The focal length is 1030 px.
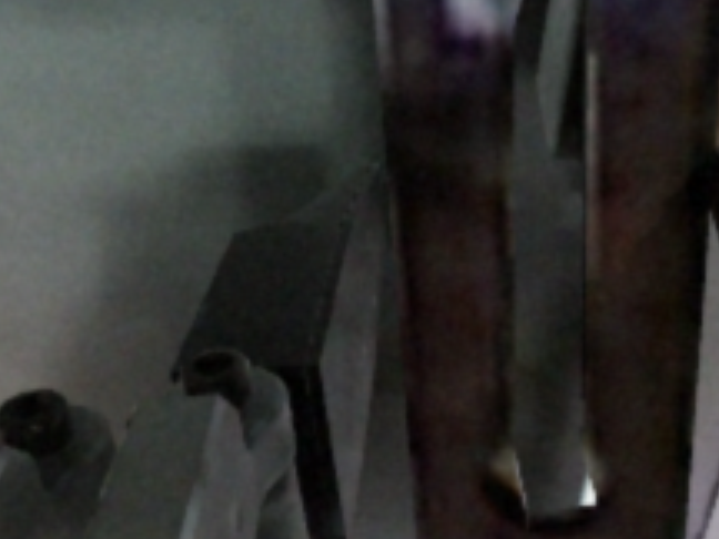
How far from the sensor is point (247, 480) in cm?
7.2

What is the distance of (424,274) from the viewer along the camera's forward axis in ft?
0.466

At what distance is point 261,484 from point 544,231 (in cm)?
13.9

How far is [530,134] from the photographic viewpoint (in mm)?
197

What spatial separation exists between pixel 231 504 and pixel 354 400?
0.036 meters

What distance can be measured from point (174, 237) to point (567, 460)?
100 mm

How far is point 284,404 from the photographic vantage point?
0.078m

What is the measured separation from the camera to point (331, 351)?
0.090 meters

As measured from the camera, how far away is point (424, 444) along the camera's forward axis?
0.156 metres

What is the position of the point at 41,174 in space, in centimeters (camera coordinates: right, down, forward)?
(-6.4, -1.9, 21.2)

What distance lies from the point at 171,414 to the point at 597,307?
88mm

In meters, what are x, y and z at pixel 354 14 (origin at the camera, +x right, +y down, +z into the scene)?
(-0.001, -0.047, 0.189)

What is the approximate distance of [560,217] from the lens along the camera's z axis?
204 mm

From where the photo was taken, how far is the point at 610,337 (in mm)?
144

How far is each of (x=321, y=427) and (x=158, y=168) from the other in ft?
0.431

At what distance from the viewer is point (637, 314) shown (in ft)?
0.465

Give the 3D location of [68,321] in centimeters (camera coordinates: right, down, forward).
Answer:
(-6.3, 1.1, 22.8)

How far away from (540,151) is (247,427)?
0.135 m
